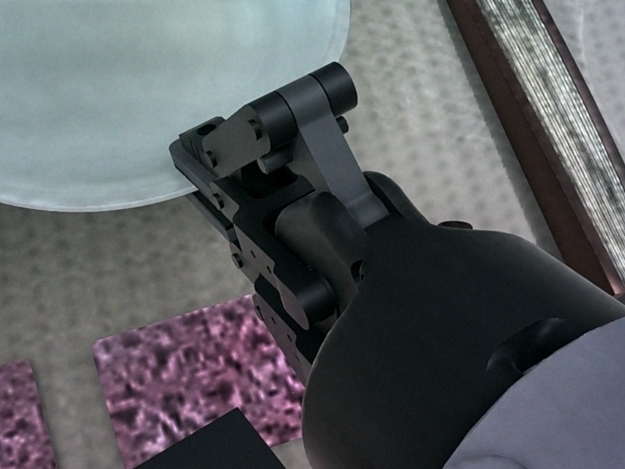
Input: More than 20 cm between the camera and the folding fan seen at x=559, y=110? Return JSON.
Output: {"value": true}
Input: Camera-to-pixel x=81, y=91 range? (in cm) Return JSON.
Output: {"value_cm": 34.7}
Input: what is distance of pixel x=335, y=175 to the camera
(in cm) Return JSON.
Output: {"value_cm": 22.4}
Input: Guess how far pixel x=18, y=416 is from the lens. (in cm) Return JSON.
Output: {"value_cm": 35.2}
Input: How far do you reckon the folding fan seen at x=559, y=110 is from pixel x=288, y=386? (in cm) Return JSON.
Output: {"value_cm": 15.9}
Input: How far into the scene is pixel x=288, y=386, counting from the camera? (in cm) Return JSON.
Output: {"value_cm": 36.8}
